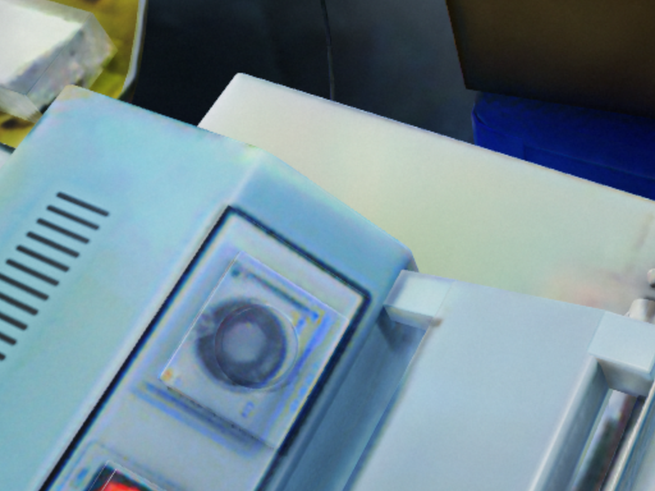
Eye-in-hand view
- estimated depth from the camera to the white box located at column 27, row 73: 64.2 cm
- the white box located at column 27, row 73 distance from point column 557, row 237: 39.4 cm
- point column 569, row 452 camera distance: 28.4 cm
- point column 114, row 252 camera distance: 34.4 cm
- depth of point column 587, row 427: 29.3 cm
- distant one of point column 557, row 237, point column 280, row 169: point column 557, row 237
